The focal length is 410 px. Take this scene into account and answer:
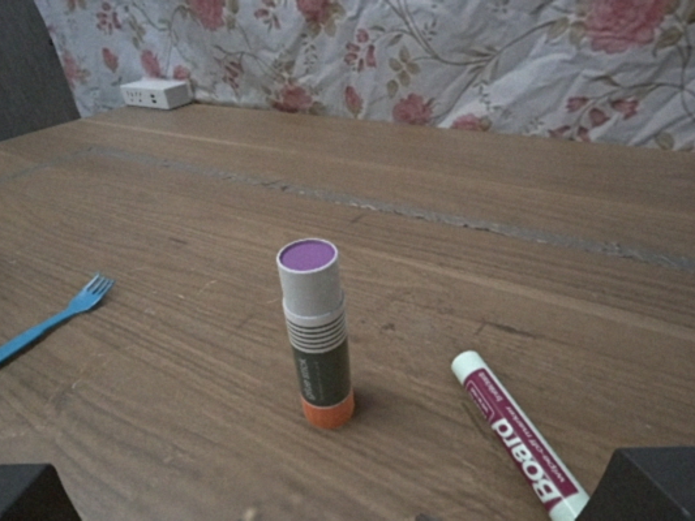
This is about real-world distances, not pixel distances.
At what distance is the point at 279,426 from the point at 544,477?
12.3cm

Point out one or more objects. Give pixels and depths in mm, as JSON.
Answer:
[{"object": "blue fork", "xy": [85, 302], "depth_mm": 302}, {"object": "white box", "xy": [158, 91], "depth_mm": 787}, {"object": "dark red marker", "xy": [560, 487], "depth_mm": 162}, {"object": "glue stick", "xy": [303, 261], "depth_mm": 161}]

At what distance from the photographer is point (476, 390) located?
205mm

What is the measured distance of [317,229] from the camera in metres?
0.376

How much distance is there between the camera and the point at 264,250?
0.352 m

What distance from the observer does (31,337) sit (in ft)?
0.886

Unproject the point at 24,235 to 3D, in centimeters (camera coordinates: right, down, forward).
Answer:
(-32.5, -2.6, 40.5)

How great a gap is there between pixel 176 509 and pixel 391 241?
242 mm

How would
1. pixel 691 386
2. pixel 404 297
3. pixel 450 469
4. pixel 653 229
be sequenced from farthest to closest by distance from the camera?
pixel 653 229, pixel 404 297, pixel 691 386, pixel 450 469

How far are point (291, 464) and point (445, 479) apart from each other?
2.80 inches

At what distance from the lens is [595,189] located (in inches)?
16.02

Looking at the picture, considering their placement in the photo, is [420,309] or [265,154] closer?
[420,309]

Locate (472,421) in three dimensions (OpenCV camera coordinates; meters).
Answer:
(0.063, 0.081, 0.207)

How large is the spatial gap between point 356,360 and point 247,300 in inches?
3.94

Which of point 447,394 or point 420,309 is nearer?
point 447,394

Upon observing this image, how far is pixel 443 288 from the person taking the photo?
0.295 m

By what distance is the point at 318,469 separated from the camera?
0.626 ft

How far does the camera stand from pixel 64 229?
40.8 cm
